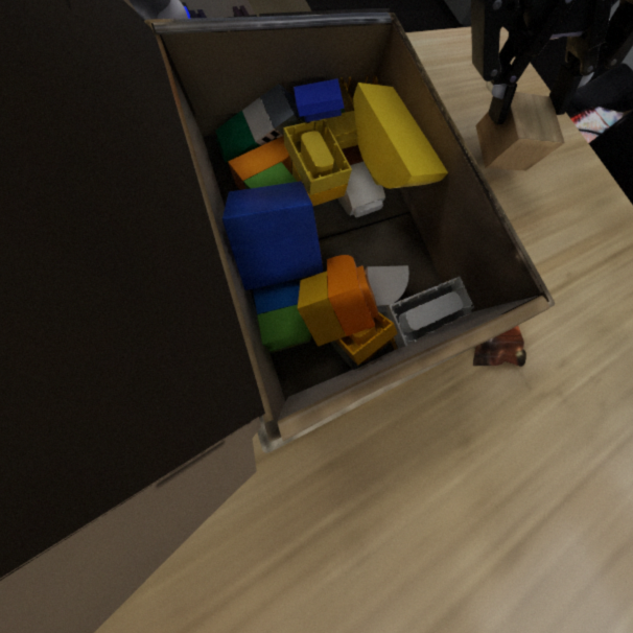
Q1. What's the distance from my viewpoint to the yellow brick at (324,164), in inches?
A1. 8.0

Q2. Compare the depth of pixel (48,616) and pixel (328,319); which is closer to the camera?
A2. pixel (48,616)

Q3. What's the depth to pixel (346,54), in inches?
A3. 7.7

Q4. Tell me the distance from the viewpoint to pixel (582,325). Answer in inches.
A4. 10.3

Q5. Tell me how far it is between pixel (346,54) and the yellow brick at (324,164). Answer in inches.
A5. 3.6

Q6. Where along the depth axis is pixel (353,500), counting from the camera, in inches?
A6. 9.6

